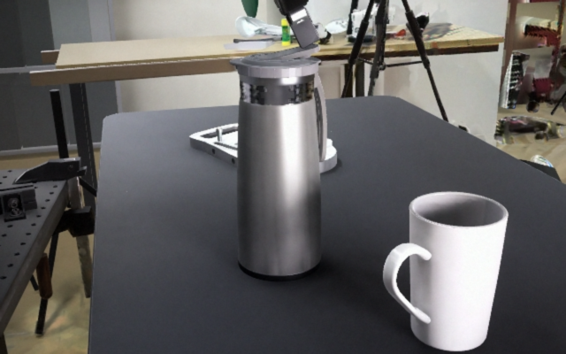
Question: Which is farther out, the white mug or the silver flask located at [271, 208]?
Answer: The silver flask lies farther out.

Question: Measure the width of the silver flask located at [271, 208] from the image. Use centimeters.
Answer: My estimate is 8.9cm.

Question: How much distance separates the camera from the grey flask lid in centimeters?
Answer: Around 65.6cm.

